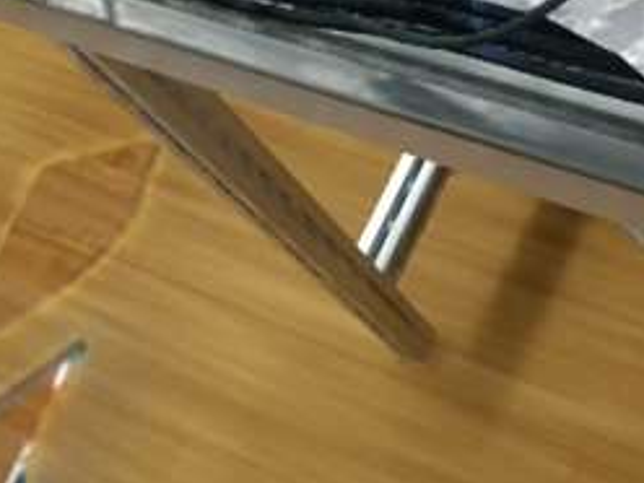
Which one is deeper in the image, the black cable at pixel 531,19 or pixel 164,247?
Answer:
pixel 164,247
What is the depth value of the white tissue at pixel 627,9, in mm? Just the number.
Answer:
354
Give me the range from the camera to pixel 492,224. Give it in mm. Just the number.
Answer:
1189
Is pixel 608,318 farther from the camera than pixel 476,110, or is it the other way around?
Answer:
pixel 608,318
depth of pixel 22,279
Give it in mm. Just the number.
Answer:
1408
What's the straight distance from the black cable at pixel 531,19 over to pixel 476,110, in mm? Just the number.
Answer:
39
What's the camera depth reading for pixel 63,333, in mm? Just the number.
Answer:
1351
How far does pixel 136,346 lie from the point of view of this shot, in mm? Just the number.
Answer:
1305
